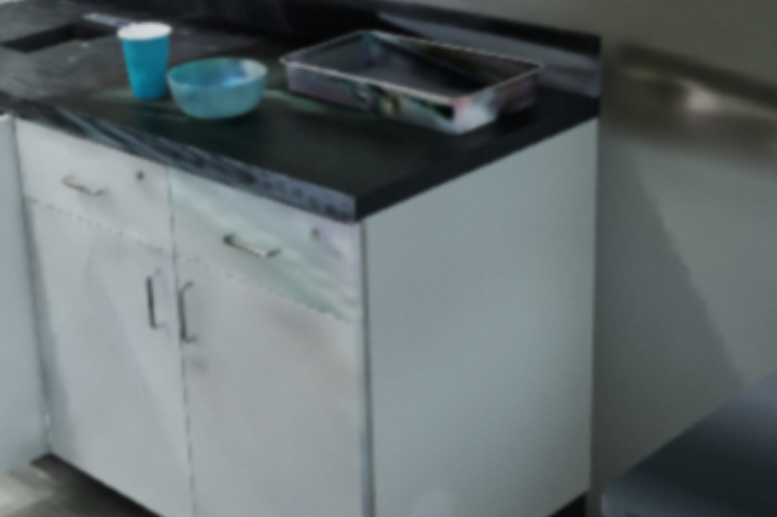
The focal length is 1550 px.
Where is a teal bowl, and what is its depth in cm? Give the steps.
Position in the image: (223, 76)
Endpoints: (171, 87), (264, 87)
Size in the image = 264 - 171 = 93 px
Actual size: about 15.6 cm
Depth = focal length * actual size / size in the image = 1550 * 15.6 / 93 = 260.0 cm
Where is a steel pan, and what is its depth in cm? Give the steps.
Position in the image: (394, 80)
Endpoints: (284, 57), (530, 104)
Size in the image = sqrt((530 - 284)^2 + (104 - 57)^2) = 250 px
Actual size: about 44.2 cm
Depth = focal length * actual size / size in the image = 1550 * 44.2 / 250 = 274.0 cm
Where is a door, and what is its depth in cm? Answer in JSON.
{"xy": [114, 407], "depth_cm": 290.4}
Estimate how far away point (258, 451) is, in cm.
259.9
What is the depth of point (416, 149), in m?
2.42
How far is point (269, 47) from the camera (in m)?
3.04
